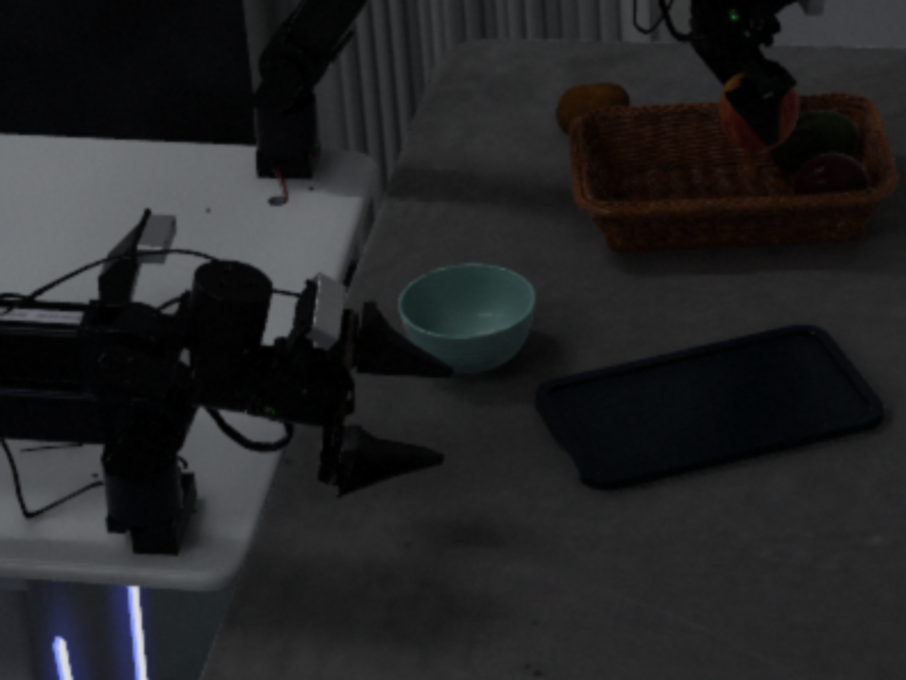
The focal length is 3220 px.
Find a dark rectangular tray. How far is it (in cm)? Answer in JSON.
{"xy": [820, 392], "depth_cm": 275.5}
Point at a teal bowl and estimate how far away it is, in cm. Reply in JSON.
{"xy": [470, 340], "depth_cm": 277.4}
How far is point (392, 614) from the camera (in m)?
2.54
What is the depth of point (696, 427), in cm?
272.4
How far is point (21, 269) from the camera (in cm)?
302.4
